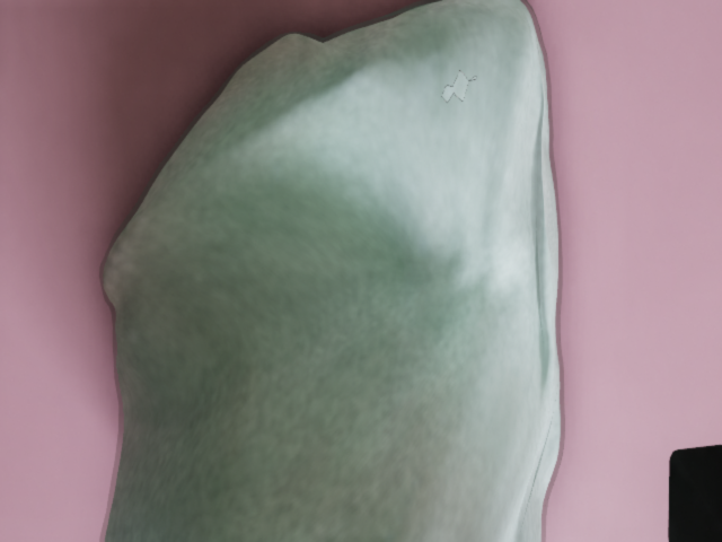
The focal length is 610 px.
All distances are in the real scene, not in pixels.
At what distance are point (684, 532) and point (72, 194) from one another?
0.433 feet

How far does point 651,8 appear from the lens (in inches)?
5.16

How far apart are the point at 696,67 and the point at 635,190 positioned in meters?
0.029

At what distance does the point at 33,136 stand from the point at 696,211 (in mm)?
148

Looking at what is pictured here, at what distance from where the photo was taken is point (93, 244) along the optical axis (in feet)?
0.454

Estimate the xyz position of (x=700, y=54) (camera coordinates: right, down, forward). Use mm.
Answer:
(73, -47, 132)

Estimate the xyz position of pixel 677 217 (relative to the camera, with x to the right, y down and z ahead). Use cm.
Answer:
(7.1, -1.2, 13.7)

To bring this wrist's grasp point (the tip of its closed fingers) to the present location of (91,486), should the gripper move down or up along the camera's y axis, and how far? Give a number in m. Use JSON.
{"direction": "down", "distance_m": 0.019}

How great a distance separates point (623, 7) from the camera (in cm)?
13.1

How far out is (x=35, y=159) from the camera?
13.6 cm

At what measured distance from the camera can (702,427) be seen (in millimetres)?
144

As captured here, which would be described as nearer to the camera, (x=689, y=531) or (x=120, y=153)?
(x=689, y=531)

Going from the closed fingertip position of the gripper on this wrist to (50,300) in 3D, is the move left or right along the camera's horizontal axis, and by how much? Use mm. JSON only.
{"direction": "left", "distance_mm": 66}

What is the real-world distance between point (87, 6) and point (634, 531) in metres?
0.173

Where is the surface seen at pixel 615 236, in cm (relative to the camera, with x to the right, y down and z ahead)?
(5.7, -0.8, 13.8)

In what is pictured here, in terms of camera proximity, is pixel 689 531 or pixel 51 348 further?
pixel 51 348

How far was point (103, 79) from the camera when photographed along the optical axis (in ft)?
0.438

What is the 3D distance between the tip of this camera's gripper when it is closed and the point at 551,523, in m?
0.083

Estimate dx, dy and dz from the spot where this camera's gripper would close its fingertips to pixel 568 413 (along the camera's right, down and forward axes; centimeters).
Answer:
(5.4, 0.1, 5.6)

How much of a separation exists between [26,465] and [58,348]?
30 millimetres

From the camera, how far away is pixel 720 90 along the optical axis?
133 mm

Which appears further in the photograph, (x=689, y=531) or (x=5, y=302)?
(x=5, y=302)

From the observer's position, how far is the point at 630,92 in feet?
0.438

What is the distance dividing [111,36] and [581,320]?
122 millimetres

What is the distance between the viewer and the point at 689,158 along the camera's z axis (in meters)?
0.135
